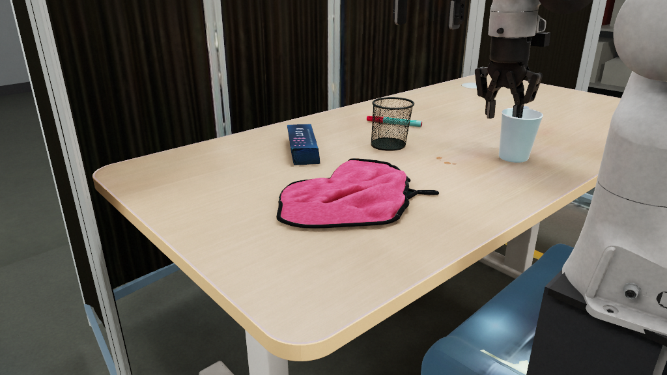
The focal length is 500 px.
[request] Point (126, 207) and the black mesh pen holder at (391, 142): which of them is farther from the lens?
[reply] The black mesh pen holder at (391, 142)
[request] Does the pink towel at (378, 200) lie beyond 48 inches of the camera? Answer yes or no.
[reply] No
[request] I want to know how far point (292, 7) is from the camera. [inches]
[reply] 64.9 inches
